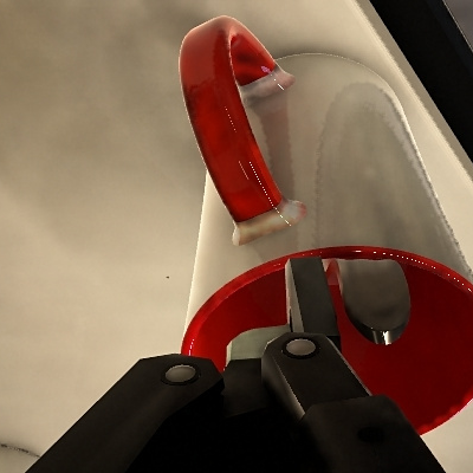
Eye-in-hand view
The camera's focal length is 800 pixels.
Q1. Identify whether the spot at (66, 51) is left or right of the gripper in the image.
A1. Looks like left.

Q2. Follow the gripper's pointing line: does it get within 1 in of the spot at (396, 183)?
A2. Yes.

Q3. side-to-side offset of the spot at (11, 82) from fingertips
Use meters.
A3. Probably 0.114 m to the left.

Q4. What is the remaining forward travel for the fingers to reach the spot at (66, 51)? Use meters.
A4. 0.137 m in the pointing direction.

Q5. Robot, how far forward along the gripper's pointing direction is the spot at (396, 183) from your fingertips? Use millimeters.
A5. About 65 mm along the axis.

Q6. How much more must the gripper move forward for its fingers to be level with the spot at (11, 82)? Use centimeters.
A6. 14.1 cm more.

